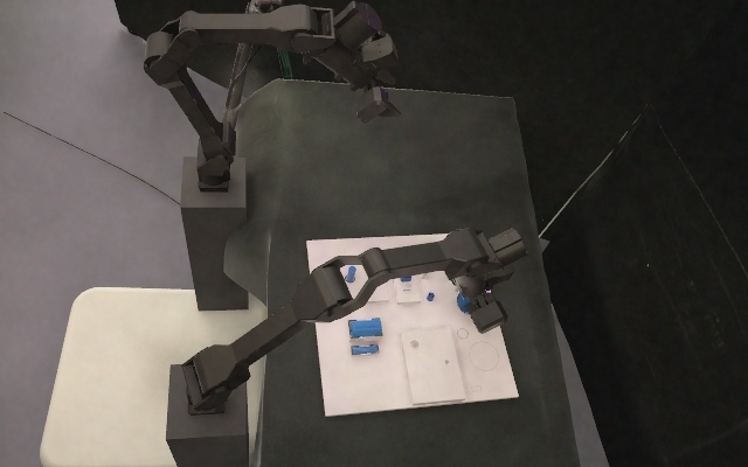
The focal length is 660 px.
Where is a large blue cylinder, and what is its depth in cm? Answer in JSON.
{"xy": [358, 327], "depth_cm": 129.0}
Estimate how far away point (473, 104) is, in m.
1.72
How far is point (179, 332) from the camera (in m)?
1.82
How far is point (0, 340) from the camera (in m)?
1.95
